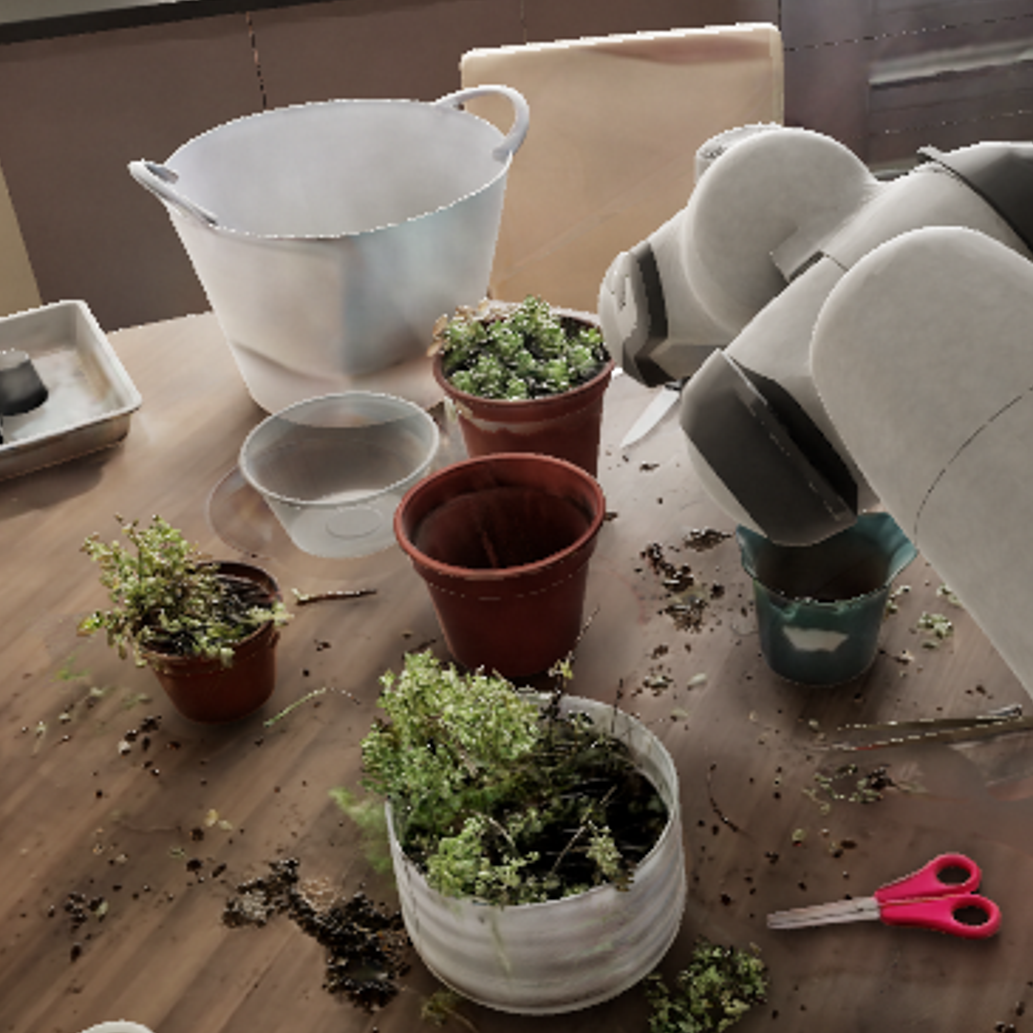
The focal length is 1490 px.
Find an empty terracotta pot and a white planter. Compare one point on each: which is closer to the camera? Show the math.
Empty terracotta pot: pixel (533, 567), depth: about 99.3 cm
White planter: pixel (519, 824), depth: about 86.4 cm
Comparison: 86.4 < 99.3
Answer: white planter
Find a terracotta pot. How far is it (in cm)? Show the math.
Location: (219, 649)
Opposite edges: (99, 579), (277, 670)
Size in the image = sqrt((277 - 99)^2 + (670 - 579)^2) = 200 px
Physical size: about 14.1 cm
Depth = focal length * physical size / size in the image = 1490 * 14.1 / 200 = 105.0 cm
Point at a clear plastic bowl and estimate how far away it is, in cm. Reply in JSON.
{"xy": [349, 468], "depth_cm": 128.6}
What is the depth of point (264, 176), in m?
1.466
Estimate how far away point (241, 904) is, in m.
0.925
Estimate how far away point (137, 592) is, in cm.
104.7
